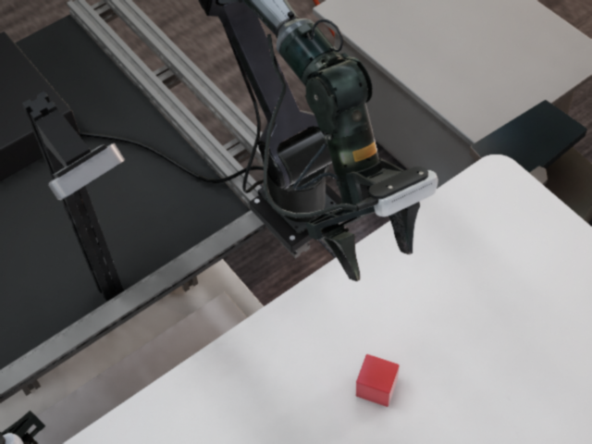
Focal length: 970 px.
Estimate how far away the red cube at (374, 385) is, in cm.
143.3
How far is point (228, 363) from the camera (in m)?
1.444
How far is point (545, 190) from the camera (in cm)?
160.0
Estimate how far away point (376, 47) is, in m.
2.182
